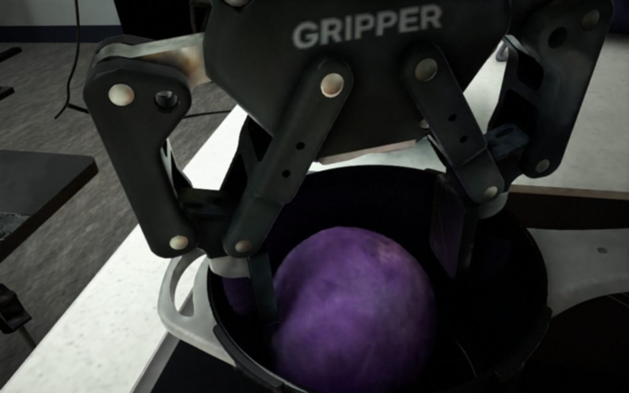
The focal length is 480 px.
**Question:** Has the point at (364,100) got more than 20 cm of space between it and the camera? True or false?
**Answer:** False

**Question:** What's the camera's distance to the point at (273,41)?
**Answer:** ~11.5 cm

**Question:** For this image, determine the depth of the point at (586,360).
**Answer:** ~21.7 cm

**Question:** Give an estimate of the distance between the point at (273,41) and the point at (284,64).
**Answer:** ~0.6 cm

**Question:** distance camera the point at (363,285)
**Answer:** ~17.8 cm

**Question:** What's the as-the-crow-flies distance from the point at (473,330) to the point at (363,285)?
**Answer:** ~7.5 cm

